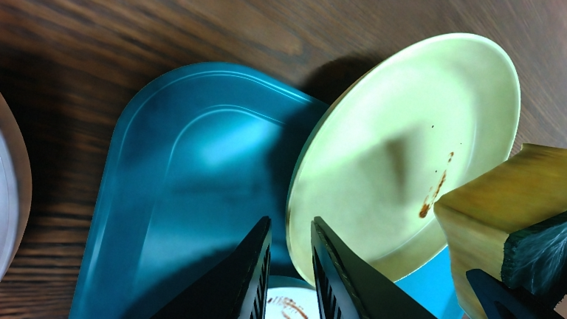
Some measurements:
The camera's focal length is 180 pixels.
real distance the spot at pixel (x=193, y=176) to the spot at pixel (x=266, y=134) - 4.7 cm.
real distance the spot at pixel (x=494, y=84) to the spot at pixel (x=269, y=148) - 15.1 cm.
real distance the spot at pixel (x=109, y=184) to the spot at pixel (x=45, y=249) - 5.4 cm.
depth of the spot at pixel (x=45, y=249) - 8.6 cm.
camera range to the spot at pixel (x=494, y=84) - 11.7 cm.
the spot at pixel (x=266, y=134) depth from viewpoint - 10.9 cm.
